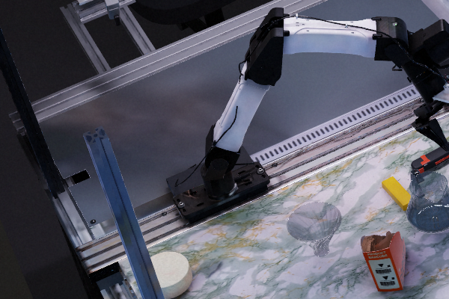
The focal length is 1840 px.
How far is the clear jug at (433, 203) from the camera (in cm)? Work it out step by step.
Physical size ≈ 12.2 cm
Edge pixels: (431, 233), (437, 171)
Size in the image = √((437 - 431)² + (233 - 171)²) = 62 px
Depth = focal length · physical size / size in the image = 1840 · 12.2 / 62 = 362.1 cm
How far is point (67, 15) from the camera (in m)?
4.44
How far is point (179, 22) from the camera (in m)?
4.88
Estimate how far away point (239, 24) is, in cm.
429.1
